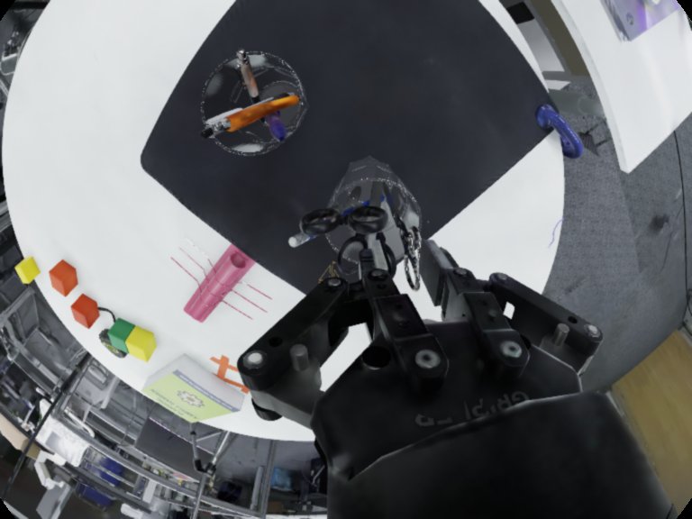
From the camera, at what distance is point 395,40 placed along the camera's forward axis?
0.782ft

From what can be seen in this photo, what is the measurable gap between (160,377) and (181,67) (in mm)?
621

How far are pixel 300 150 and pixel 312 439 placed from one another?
30.46 inches

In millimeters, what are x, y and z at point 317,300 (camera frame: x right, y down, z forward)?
(-10, 15, 106)

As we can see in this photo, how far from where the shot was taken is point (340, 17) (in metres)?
0.23

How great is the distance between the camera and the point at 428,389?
65mm

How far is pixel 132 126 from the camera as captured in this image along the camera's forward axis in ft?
0.94

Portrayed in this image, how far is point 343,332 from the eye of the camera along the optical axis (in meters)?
0.12

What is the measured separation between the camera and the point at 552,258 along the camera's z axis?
1.227ft

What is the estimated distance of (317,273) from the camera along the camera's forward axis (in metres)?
0.40

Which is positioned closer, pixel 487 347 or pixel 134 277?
pixel 487 347

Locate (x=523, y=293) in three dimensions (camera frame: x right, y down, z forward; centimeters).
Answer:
(7.4, 1.4, 10.4)

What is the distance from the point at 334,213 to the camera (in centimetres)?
20.8

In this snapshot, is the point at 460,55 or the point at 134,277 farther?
the point at 134,277

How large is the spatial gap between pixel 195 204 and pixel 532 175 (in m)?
0.45

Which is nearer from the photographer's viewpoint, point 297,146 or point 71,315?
point 297,146

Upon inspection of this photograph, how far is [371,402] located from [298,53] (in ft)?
1.04
